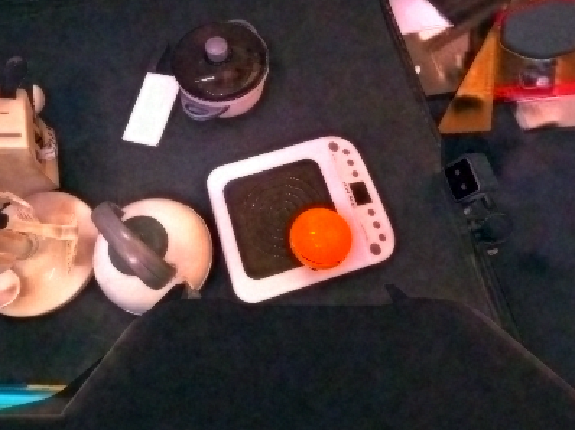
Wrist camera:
how far in front of the tool tip is the white kettle at (159,277), along the approach Answer: about 14.2 centimetres
gripper axis vs the orange at (314,228): inside 4.4 centimetres? Write 1 for yes and 0 for no. Answer: 0
Find the left/right offset of the white cleaver at (156,98) relative to the tips of the gripper. Answer: left by 16.0 centimetres
How far should I advance the hand so its fingertips are level with the white cleaver at (156,98)? Answer: about 38.4 centimetres
How far across, left or right, is the white kettle at (159,277) from the jaws? Answer: left by 10.2 centimetres
Should the end effector go left or right so it's aligned with the spot at (210,106)? Answer: left
is the gripper right of the spot at (152,194)
Write 1 for yes and 0 for no. Answer: 1
Left or right of the gripper: the spot at (200,212)? Answer: left
